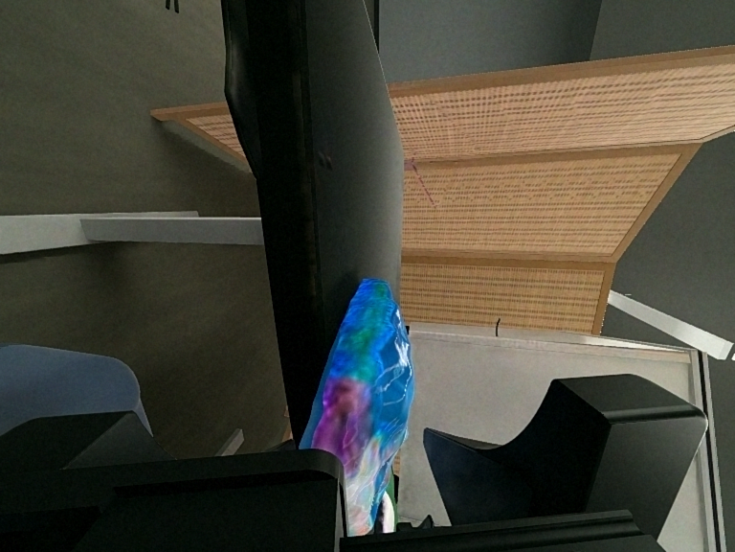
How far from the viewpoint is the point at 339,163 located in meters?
0.136

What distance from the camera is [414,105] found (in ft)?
2.062

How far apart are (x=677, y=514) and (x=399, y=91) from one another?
976 millimetres

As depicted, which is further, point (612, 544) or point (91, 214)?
point (91, 214)

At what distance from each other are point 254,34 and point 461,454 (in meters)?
0.179

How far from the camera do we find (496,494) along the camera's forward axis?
6.9 cm

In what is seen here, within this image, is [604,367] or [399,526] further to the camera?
[604,367]

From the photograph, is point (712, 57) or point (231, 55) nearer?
point (231, 55)

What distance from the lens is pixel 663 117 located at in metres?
0.652

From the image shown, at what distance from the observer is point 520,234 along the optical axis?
43.50 inches

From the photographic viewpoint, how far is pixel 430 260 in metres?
1.271

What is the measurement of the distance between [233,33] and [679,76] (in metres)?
0.892

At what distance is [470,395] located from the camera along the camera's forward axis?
1.587 feet

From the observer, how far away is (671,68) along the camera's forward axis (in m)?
0.480

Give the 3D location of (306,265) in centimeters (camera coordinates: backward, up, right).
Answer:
(-11.3, 0.5, -2.9)

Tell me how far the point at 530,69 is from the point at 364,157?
0.583 metres

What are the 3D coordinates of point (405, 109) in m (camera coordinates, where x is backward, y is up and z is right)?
(-0.646, 0.453, 0.103)
